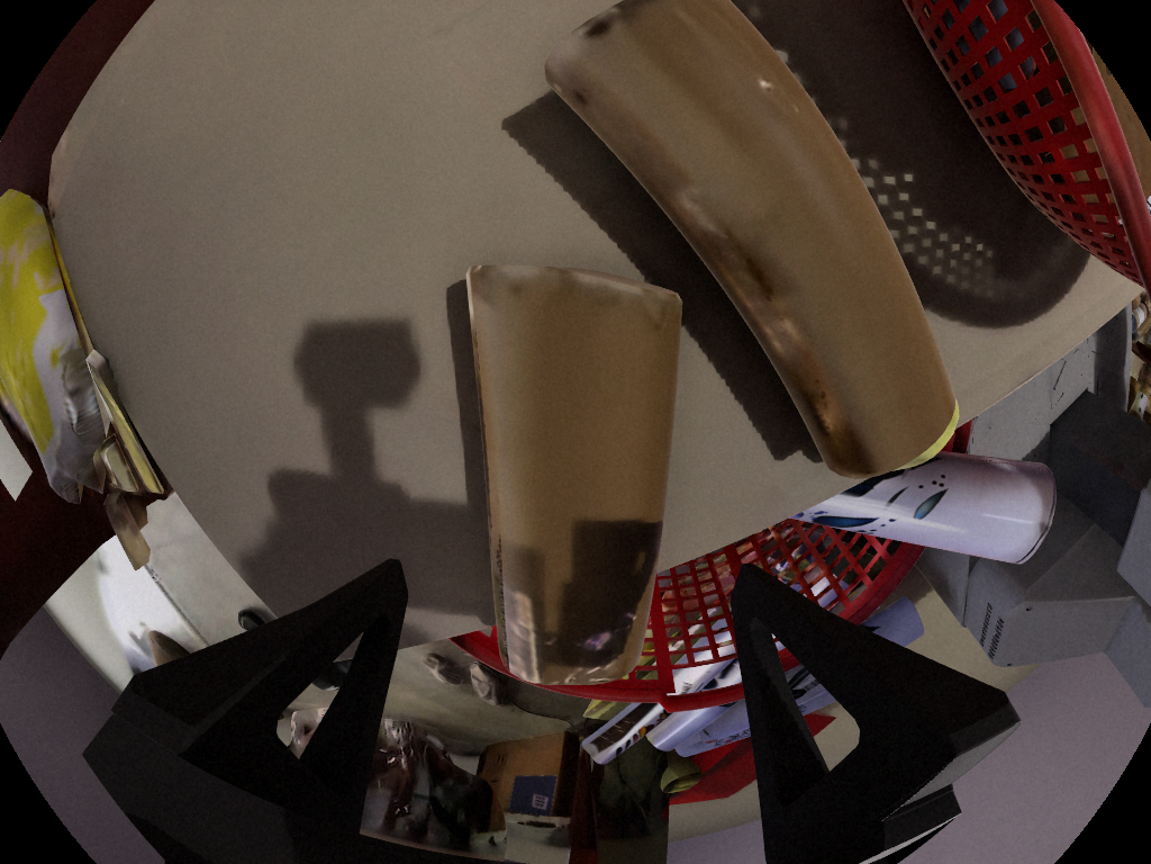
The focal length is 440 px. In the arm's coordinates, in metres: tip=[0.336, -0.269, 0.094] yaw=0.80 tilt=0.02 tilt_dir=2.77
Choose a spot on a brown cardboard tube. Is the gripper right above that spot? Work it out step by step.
Brown cardboard tube: at (555, 416)
Going straight down, the gripper lands at: (571, 529)
Error right in the image ≈ -0.006 m
Error up in the image ≈ 0.036 m
Image right, in the arm's axes = (cos(yaw), sin(yaw)) = (cos(0.80), sin(0.80)) = (0.697, 0.717)
Image up, in the arm's axes = (-sin(yaw), cos(yaw)) = (-0.717, 0.697)
Move = error right × image right + error up × image up = -0.006 × (0.697, 0.717) + 0.036 × (-0.717, 0.697) = (-0.030, 0.021) m
Target = tip + move = (0.336, -0.269) + (-0.030, 0.021) = (0.306, -0.248) m
Distance to move = √((-0.030)² + 0.021²) = 0.037 m
Lined up (within 0.02 m)? 0.037 ≥ 0.02, so no
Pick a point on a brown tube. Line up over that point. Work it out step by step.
Brown tube: at (703, 72)
Going straight down, the gripper lands at: (571, 529)
Error right in the image ≈ 0.024 m
Error up in the image ≈ 0.127 m
Image right, in the arm's axes = (cos(yaw), sin(yaw)) = (cos(0.80), sin(0.80)) = (0.697, 0.717)
Image up, in the arm's axes = (-sin(yaw), cos(yaw)) = (-0.717, 0.697)
Move = error right × image right + error up × image up = 0.024 × (0.697, 0.717) + 0.127 × (-0.717, 0.697) = (-0.074, 0.106) m
Target = tip + move = (0.336, -0.269) + (-0.074, 0.106) = (0.262, -0.163) m
Distance to move = √((-0.074)² + 0.106²) = 0.129 m
Lined up to begin with (within 0.02 m)? 0.129 ≥ 0.02, so no
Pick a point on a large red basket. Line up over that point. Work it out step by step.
Large red basket: at (645, 689)
Going straight down, the gripper lands at: (571, 529)
Error right in the image ≈ 0.086 m
Error up in the image ≈ -0.318 m
Image right, in the arm's axes = (cos(yaw), sin(yaw)) = (cos(0.80), sin(0.80)) = (0.697, 0.717)
Image up, in the arm's axes = (-sin(yaw), cos(yaw)) = (-0.717, 0.697)
Move = error right × image right + error up × image up = 0.086 × (0.697, 0.717) + (-0.318) × (-0.717, 0.697) = (0.288, -0.160) m
Target = tip + move = (0.336, -0.269) + (0.288, -0.160) = (0.624, -0.429) m
Distance to move = √(0.288² + (-0.160)²) = 0.329 m
Lined up to begin with (within 0.02 m)? 0.329 ≥ 0.02, so no
